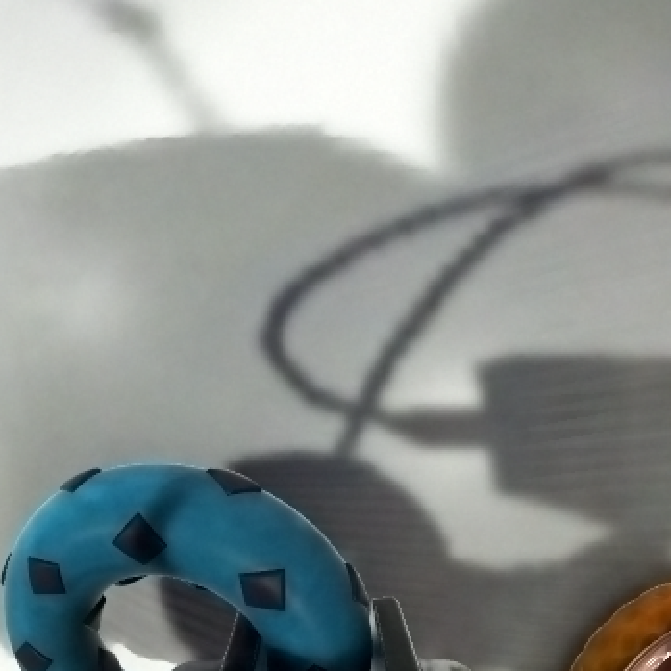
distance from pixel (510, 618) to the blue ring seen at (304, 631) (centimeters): 10.4
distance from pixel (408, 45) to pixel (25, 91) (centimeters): 14.5
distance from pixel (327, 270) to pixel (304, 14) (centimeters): 9.7
